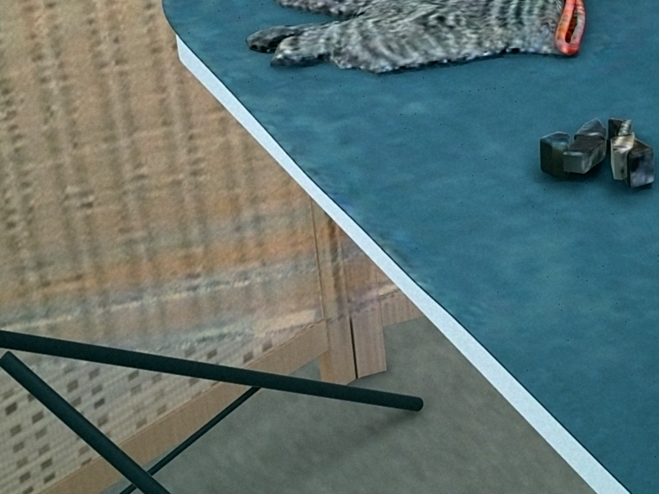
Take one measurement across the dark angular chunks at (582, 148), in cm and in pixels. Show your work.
Actual size ~ 3.6 cm
Opposite edges: (540, 163), (606, 140)
Apparent size = sqrt((606 - 540)**2 + (163 - 140)**2) = 70 px
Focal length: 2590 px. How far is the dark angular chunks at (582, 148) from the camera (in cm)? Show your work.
Depth = focal length * actual size / apparent size = 2590 * 3.6 / 70 = 133.2 cm
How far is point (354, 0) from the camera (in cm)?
149.4
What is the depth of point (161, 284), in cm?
221.6
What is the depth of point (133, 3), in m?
2.08
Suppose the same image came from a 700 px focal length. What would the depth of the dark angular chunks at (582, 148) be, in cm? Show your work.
Depth = focal length * actual size / apparent size = 700 * 3.6 / 70 = 36.0 cm
